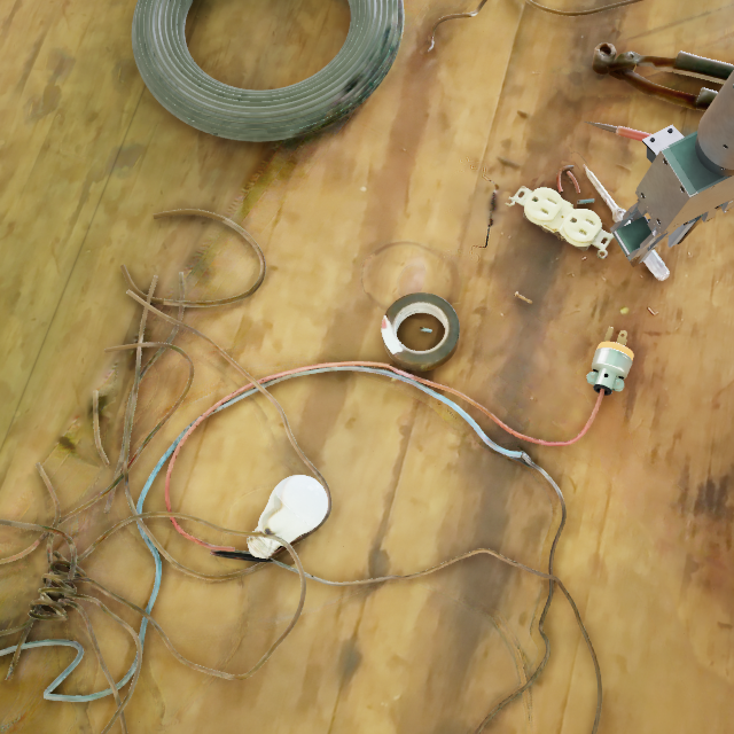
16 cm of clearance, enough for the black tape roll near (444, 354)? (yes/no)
Yes
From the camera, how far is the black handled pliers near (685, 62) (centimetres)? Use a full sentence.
The depth of the black handled pliers near (685, 62) is 108.6 cm.
